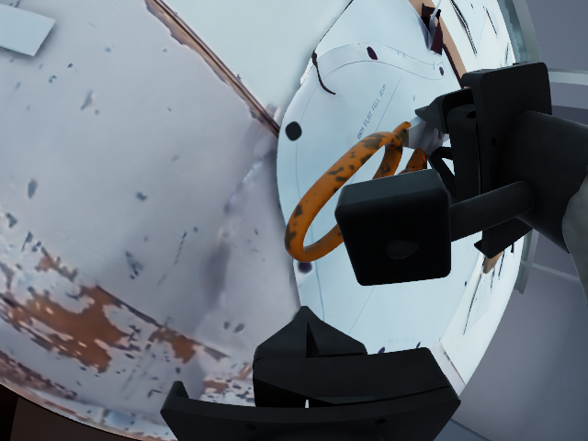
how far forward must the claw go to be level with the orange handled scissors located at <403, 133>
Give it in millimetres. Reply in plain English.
For the fingertips to be even with the orange handled scissors located at <403, 133>, the arm must advance 17 mm.
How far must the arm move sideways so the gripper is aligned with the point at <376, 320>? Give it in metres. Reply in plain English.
The sideways correction needed to align the end effector with the point at <376, 320> is 0.099 m right.
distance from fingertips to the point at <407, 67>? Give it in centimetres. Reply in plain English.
The gap between the jaw tips and the point at <407, 67> is about 28.3 cm.
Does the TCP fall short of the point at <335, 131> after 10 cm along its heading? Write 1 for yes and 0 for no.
0
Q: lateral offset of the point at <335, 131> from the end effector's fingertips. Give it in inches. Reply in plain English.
The left/right displacement of the point at <335, 131> relative to the tool tip is 1.1 in right.
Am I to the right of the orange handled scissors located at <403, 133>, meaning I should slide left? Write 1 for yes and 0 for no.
0
